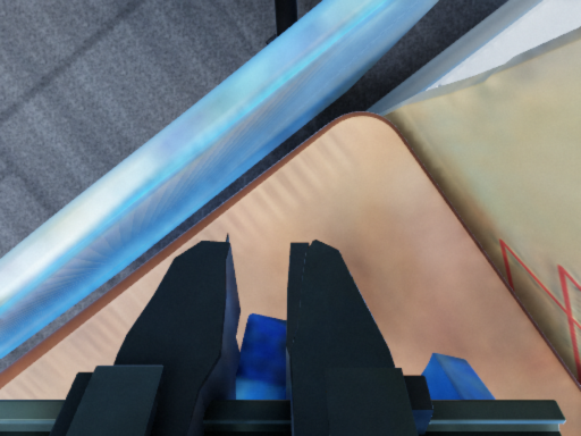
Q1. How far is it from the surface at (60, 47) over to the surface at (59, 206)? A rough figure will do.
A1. 0.30 m

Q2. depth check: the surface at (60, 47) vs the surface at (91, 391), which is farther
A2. the surface at (60, 47)

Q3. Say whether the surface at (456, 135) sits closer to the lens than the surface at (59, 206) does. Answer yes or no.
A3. yes

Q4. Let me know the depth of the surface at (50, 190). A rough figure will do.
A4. 0.83 m

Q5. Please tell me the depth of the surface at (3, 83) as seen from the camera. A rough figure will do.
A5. 0.80 m

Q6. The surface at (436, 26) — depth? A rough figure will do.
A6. 0.78 m

